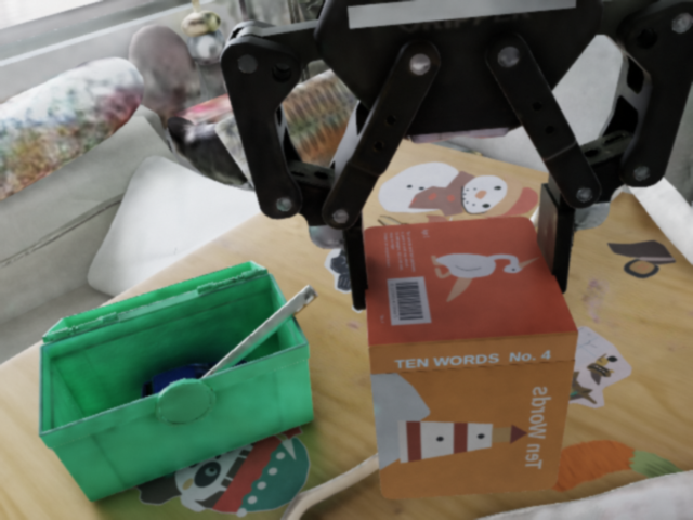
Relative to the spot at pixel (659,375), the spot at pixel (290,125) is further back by 1044 mm.
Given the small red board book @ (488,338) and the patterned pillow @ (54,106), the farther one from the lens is the patterned pillow.
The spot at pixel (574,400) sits 390 mm from the camera.
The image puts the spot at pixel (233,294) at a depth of 421 mm.
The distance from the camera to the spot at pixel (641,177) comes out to 223 mm.
